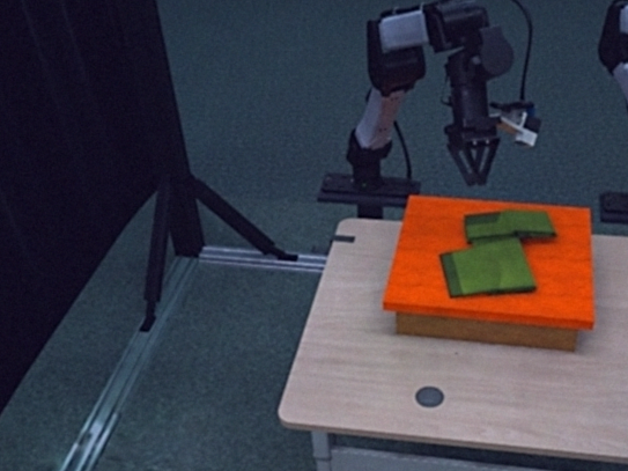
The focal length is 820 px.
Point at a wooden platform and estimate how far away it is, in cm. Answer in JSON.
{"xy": [407, 282], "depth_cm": 145.7}
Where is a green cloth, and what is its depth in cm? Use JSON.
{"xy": [486, 267], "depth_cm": 146.2}
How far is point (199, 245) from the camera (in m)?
2.73
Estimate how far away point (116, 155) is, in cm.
284.5
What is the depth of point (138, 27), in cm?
221.2
